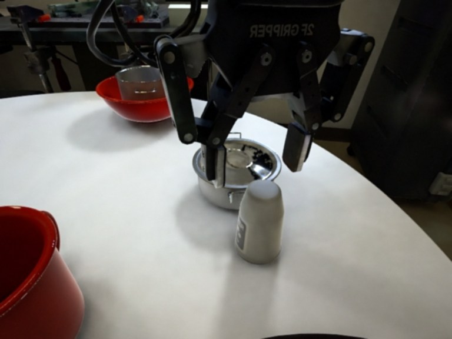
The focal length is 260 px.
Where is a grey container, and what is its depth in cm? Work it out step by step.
Location: (265, 226)
Edges: (237, 220), (283, 224)
Size in pixels = sqrt((283 - 237)**2 + (224 - 220)**2) = 46 px
Physical size ~ 3.8 cm
Distance from the camera = focal length * physical size / size in pixels = 260 * 3.8 / 46 = 21.5 cm
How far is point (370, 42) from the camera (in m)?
0.166
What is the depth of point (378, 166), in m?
1.283
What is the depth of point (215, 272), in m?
0.230
